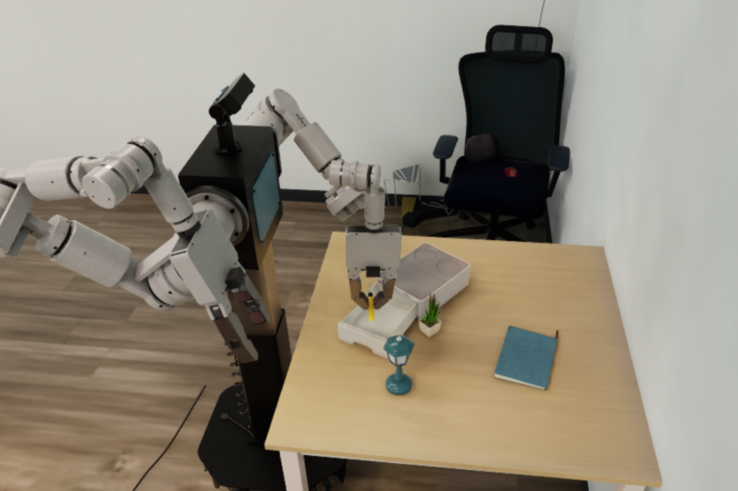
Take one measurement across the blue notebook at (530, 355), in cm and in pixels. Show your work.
True size ≈ 15.0 cm
Opposite edges: (501, 349), (552, 360)
Size in pixels = √((552 − 501)² + (360 − 349)²) = 52 px
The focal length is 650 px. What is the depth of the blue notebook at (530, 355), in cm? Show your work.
Distance = focal length × true size ÷ size in pixels = 650 × 15.0 ÷ 52 = 187.5 cm
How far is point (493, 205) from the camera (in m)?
3.198
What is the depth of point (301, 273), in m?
3.538
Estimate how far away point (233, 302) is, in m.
1.942
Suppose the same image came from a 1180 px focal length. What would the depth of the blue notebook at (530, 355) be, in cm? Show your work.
Distance = focal length × true size ÷ size in pixels = 1180 × 15.0 ÷ 52 = 340.4 cm
